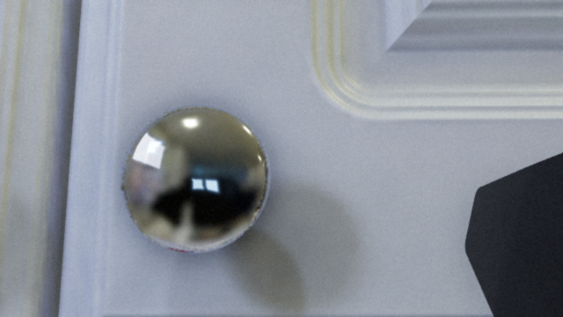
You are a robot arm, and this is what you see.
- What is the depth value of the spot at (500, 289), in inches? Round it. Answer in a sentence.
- I'd estimate 3 inches.
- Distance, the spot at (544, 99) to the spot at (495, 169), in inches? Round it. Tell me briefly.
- Roughly 1 inch.
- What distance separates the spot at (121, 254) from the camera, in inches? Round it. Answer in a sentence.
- That's 5 inches.
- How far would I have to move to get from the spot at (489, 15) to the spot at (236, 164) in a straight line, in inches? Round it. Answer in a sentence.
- I'd say 3 inches.
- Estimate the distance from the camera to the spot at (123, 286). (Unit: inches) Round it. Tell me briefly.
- 5 inches.
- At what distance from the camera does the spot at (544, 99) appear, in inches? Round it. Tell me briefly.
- About 5 inches from the camera.
